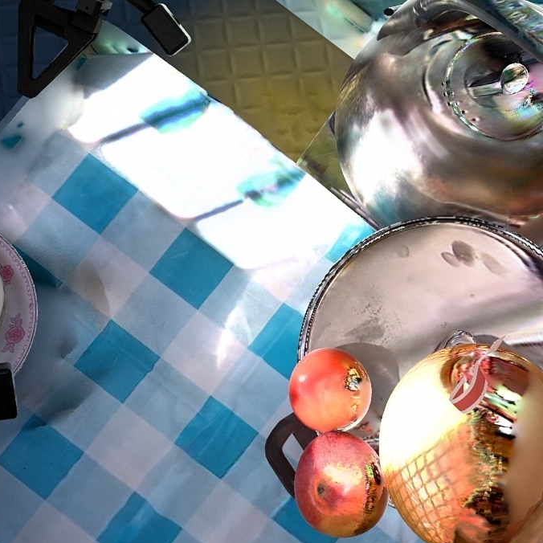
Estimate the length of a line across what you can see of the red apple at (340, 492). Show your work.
Physical size ≈ 8.8 cm
Endpoints: (325, 432), (352, 536)
Apparent size = √((352 - 325)² + (536 - 432)²) = 107 px
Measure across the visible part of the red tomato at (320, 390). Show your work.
Physical size ≈ 6.8 cm
Endpoints: (288, 390), (370, 390)
Apparent size = 370 - 288 = 82 px
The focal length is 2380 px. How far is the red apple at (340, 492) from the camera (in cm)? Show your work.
Depth = focal length × physical size / apparent size = 2380 × 8.8 / 107 = 195.7 cm
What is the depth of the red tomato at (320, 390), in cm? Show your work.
Depth = focal length × physical size / apparent size = 2380 × 6.8 / 82 = 197.4 cm
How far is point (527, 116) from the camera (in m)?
2.044
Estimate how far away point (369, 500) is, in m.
1.920
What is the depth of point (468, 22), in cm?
207.0
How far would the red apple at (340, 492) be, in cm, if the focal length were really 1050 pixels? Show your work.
Depth = focal length × physical size / apparent size = 1050 × 8.8 / 107 = 86.4 cm
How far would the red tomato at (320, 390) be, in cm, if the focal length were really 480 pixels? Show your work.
Depth = focal length × physical size / apparent size = 480 × 6.8 / 82 = 39.8 cm
